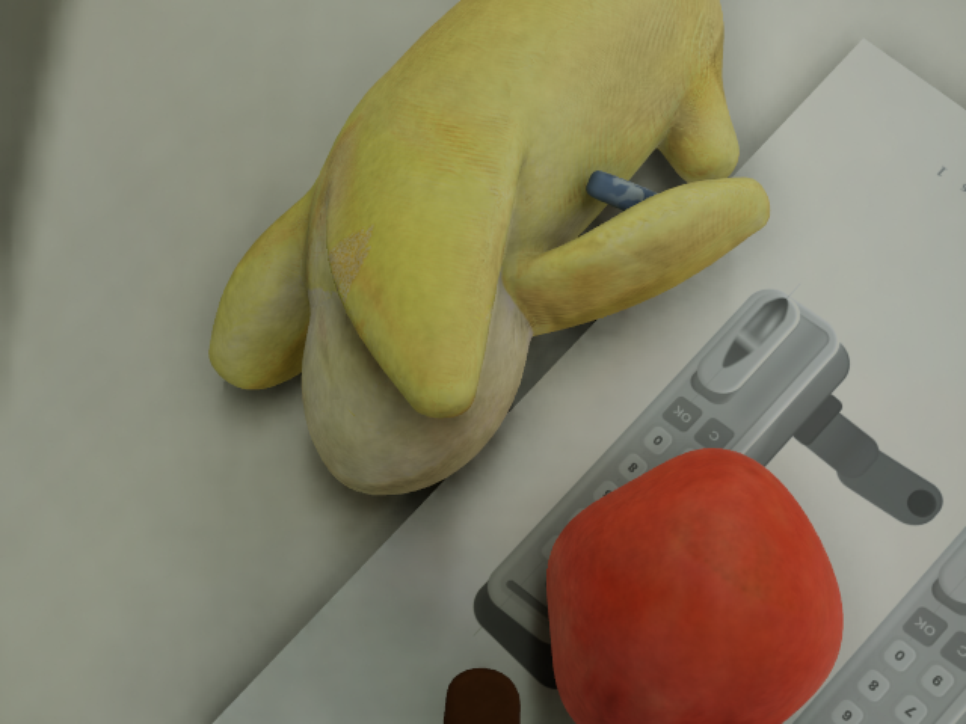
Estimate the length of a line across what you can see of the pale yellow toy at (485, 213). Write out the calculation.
Real size: about 12.1 cm
Edges: (268, 387), (724, 24)
Apparent size = sqrt((724 - 268)^2 + (387 - 24)^2) = 583 px
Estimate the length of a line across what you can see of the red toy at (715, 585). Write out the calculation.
Real size: about 4.9 cm
Edges: (546, 585), (838, 585)
Apparent size = 838 - 546 = 292 px
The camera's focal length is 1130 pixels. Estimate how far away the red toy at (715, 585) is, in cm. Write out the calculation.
Distance from the camera = focal length * real size / apparent size = 1130 * 4.9 / 292 = 19.0 cm
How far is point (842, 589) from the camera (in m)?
0.225
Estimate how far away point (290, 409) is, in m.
0.252
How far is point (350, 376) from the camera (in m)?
0.208
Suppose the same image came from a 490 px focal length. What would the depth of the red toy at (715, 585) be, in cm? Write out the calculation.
Distance from the camera = focal length * real size / apparent size = 490 * 4.9 / 292 = 8.2 cm
